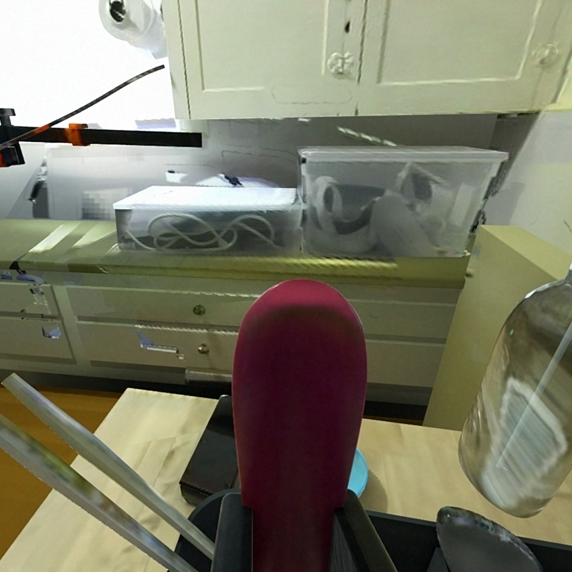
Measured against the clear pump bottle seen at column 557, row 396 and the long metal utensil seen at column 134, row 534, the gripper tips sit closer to the long metal utensil.
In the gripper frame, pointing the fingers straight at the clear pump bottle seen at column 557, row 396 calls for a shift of 18.9 cm to the right and 1.1 cm down.
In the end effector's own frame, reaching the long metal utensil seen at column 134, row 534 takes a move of 4.8 cm to the left, 2.9 cm down and 4.4 cm forward.
